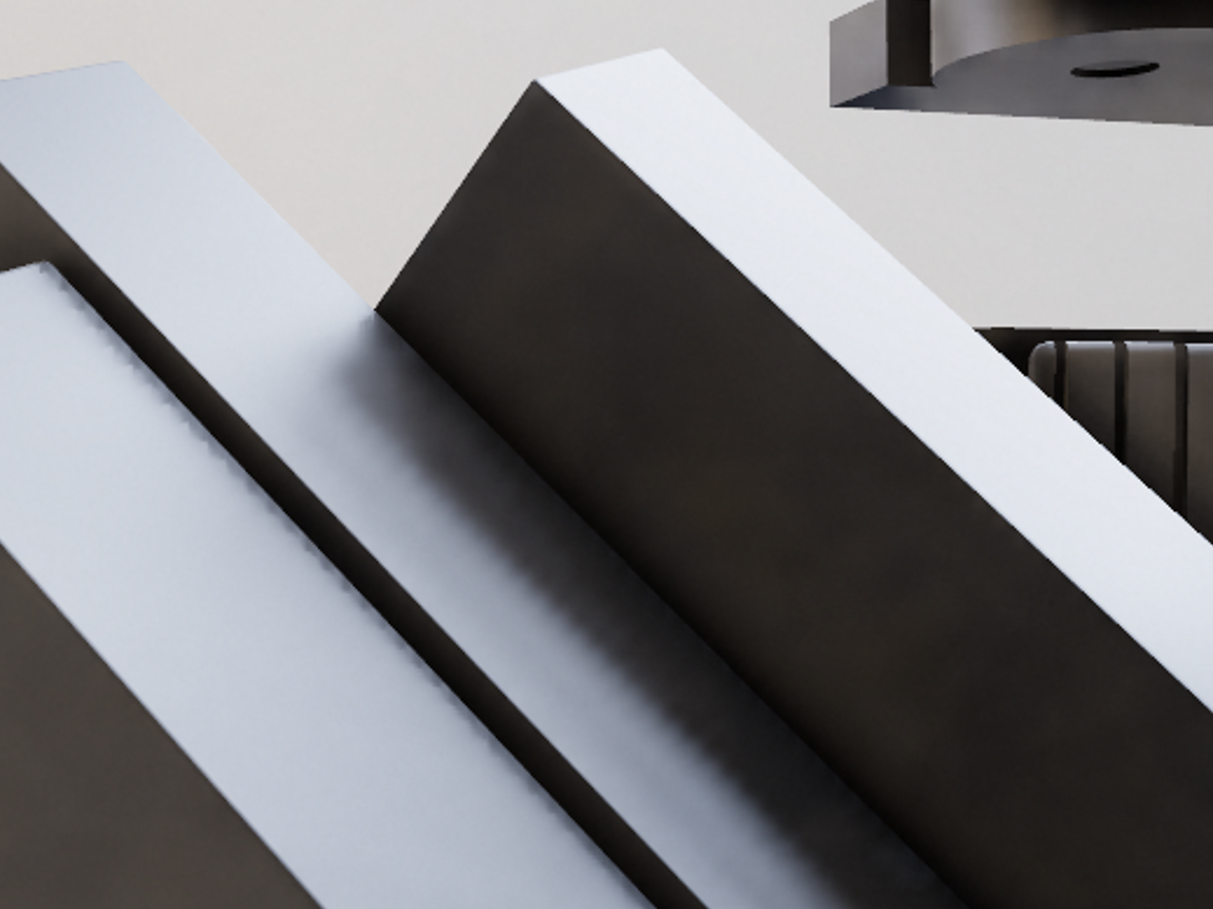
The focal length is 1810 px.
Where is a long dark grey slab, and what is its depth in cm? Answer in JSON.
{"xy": [1041, 618], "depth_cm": 9.4}
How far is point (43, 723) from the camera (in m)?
0.088
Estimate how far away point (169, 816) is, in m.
0.084
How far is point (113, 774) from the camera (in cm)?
8.6
